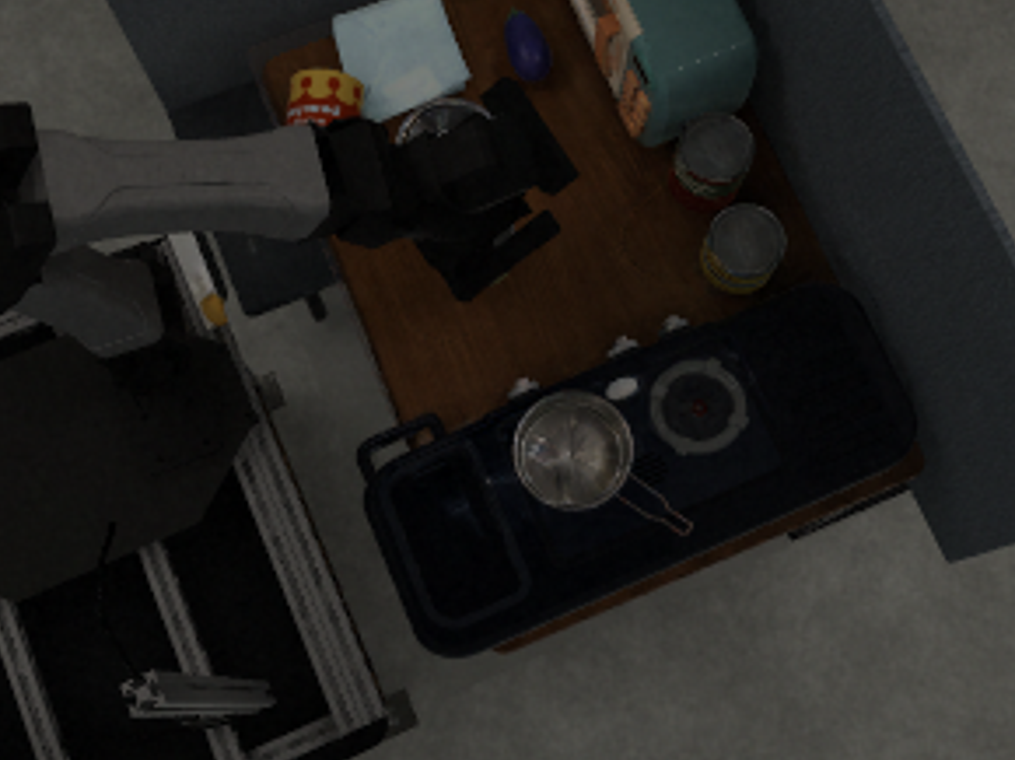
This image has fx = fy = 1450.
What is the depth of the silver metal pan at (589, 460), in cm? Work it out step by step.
True size ~ 8.2 cm
Edge pixels: (551, 507), (632, 454)
Size in pixels = sqrt((632 - 551)**2 + (507 - 454)**2) = 97 px
Depth = focal length * true size / size in pixels = 1450 * 8.2 / 97 = 122.6 cm
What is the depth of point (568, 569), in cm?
119.4
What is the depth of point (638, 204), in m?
1.327
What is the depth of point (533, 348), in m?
1.287
